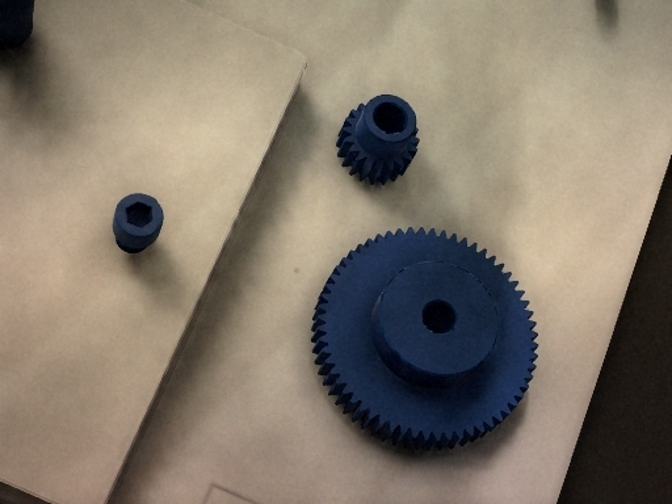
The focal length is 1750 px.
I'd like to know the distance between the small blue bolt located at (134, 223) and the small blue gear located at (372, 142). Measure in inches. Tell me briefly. Around 2.9 inches, point to point.
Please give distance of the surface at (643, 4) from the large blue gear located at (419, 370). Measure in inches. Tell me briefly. Roughly 6.3 inches in a straight line.
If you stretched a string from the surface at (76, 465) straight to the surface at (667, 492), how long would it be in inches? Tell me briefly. My estimate is 6.6 inches.
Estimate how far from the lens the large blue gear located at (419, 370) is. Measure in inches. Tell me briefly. 18.2 inches or so.
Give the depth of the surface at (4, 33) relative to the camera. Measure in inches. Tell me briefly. Maybe 18.7 inches.
